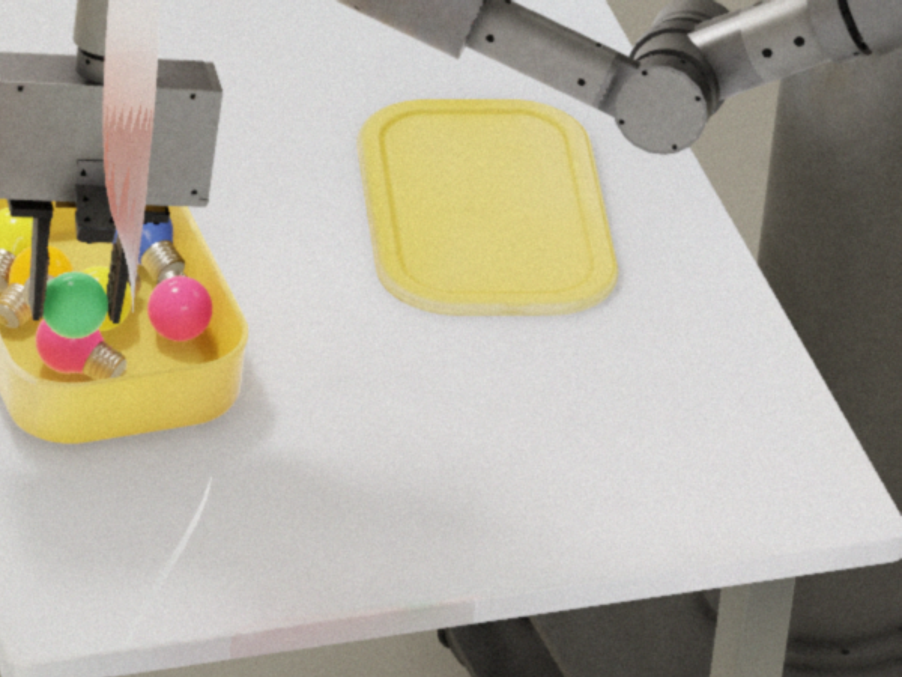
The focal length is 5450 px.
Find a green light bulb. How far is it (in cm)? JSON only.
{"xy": [81, 316], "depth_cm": 351.8}
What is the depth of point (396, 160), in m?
3.812
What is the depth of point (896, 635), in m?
4.115
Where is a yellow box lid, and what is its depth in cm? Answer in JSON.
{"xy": [514, 179], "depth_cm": 379.8}
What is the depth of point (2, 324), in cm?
364.5
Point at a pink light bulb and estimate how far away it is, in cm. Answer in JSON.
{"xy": [169, 306], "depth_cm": 362.0}
